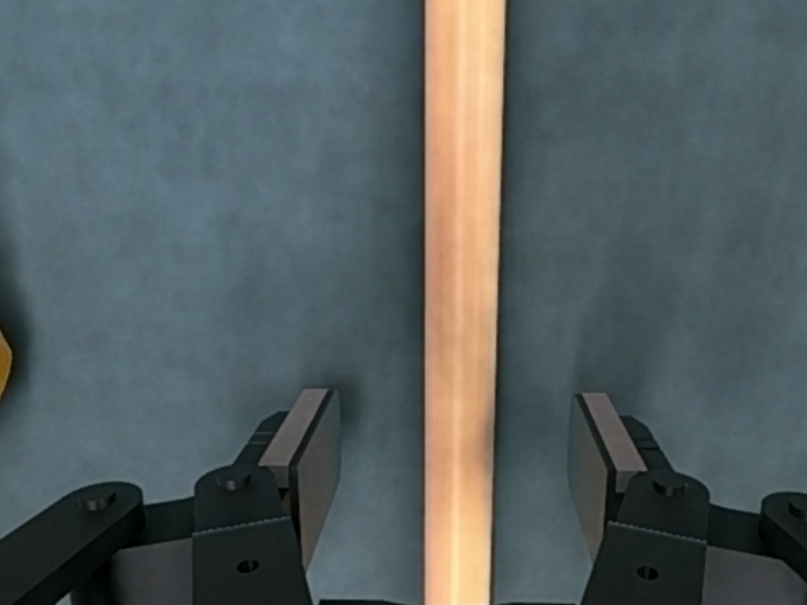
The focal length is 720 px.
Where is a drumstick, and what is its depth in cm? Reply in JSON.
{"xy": [463, 138], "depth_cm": 13.4}
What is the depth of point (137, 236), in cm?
15.6
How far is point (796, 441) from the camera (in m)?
0.165
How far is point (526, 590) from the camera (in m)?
0.177
